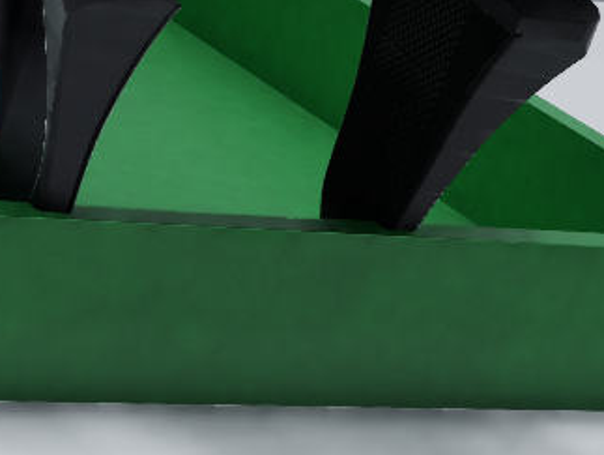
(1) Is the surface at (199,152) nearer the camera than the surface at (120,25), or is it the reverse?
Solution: the surface at (120,25)
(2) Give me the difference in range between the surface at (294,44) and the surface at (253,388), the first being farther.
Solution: about 22.6 centimeters
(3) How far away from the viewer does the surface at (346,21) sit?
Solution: about 90.6 centimeters
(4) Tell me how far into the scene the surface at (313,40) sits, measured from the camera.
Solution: about 91.9 centimeters
